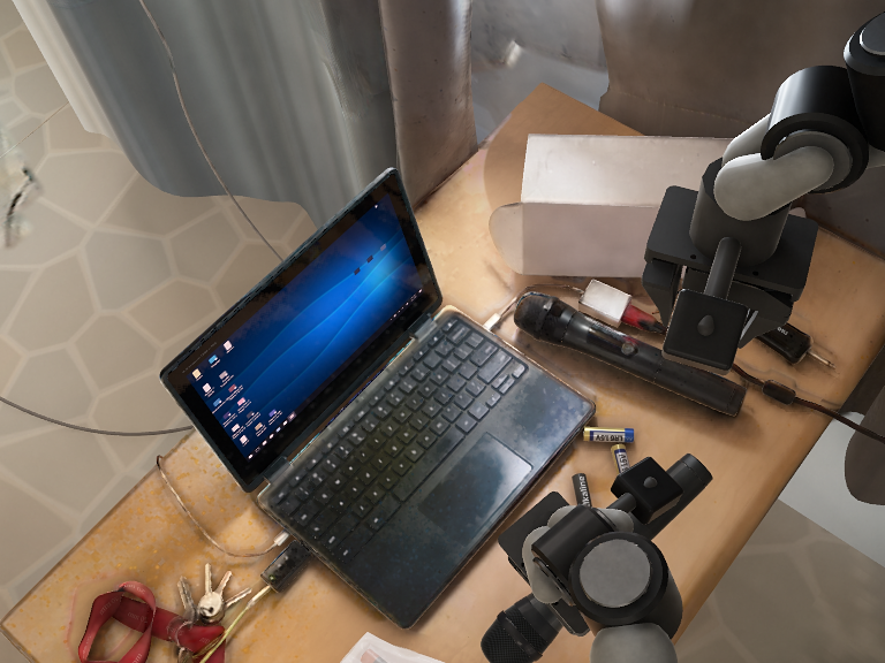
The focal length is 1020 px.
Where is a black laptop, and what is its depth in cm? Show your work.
Position in the image: (462, 465)
Edges: (268, 272), (497, 528)
Apparent size = √((497 - 268)² + (528 - 272)²) = 343 px
Actual size ≈ 33.1 cm
Depth = focal length × actual size / apparent size = 1020 × 33.1 / 343 = 98.4 cm
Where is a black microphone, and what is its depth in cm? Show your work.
Position in the image: (581, 332)
Edges: (517, 303), (656, 373)
Apparent size = √((656 - 517)² + (373 - 303)²) = 156 px
Actual size ≈ 16.2 cm
Depth = focal length × actual size / apparent size = 1020 × 16.2 / 156 = 105.9 cm
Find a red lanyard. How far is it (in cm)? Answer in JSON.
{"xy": [159, 619], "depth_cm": 97.8}
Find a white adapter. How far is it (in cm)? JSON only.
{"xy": [603, 300], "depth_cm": 110.4}
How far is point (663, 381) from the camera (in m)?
1.04
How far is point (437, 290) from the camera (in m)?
1.11
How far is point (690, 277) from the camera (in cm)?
66.3
